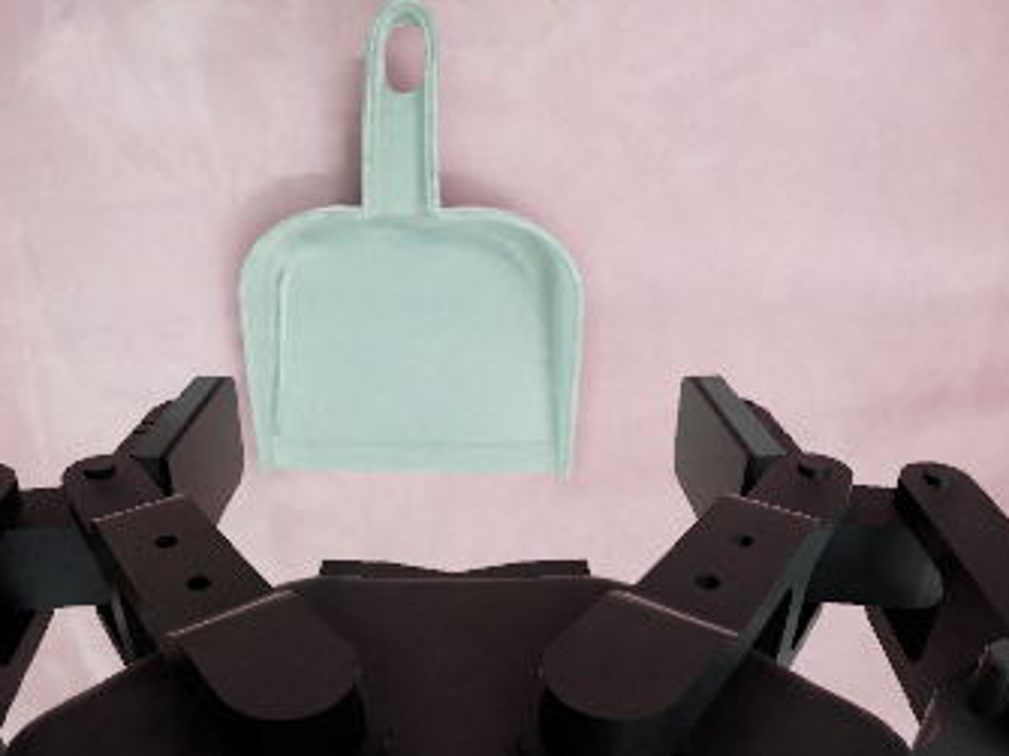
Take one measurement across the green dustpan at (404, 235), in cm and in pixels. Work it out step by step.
True span: about 11.2 cm
Edge pixels: (265, 234), (553, 237)
Span in pixels = sqrt((553 - 265)^2 + (237 - 234)^2) = 288 px
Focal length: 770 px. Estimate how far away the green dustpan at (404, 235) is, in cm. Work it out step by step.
Depth = focal length * true span / span in pixels = 770 * 11.2 / 288 = 29.9 cm
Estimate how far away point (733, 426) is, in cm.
11.9
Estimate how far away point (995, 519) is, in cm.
8.4
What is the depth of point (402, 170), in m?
0.295
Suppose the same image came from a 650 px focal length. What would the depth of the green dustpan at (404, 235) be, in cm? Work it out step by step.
Depth = focal length * true span / span in pixels = 650 * 11.2 / 288 = 25.3 cm
